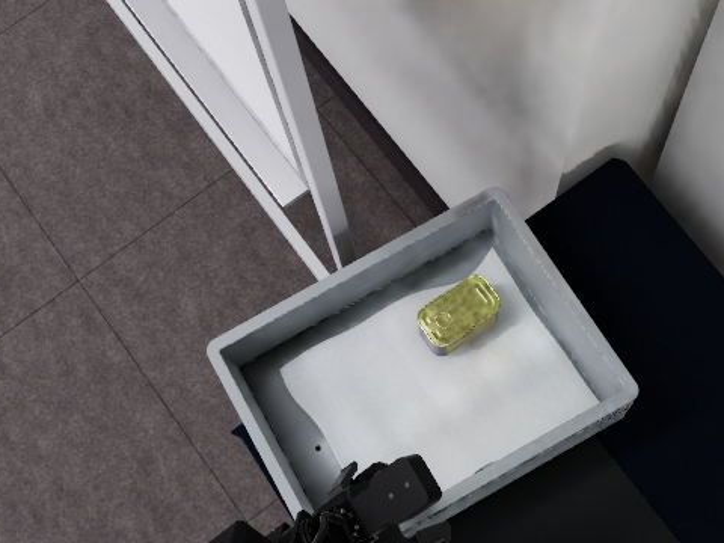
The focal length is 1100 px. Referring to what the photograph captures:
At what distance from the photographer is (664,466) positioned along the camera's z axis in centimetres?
128.4

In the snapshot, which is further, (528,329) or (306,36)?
(306,36)

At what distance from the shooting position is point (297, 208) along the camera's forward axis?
221.4cm

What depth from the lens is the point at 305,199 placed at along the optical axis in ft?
7.281

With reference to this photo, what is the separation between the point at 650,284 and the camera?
1356 millimetres

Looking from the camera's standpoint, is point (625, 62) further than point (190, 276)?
No

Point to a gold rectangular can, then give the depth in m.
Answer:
(457, 309), 1.309 m

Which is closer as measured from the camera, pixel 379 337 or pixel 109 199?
pixel 379 337

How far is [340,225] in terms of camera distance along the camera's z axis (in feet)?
4.413

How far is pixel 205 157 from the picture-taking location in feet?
7.447

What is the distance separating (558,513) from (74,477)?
1.120 metres

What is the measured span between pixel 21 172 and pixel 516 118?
124.5cm

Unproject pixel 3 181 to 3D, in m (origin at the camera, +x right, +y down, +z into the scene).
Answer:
(-0.752, -0.188, 2.295)

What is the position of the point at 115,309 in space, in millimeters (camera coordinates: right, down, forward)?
(-491, 77, 2180)

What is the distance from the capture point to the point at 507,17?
1.273m

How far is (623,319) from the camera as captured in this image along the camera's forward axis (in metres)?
1.346

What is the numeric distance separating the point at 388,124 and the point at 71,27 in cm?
79.4

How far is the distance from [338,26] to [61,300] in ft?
2.575
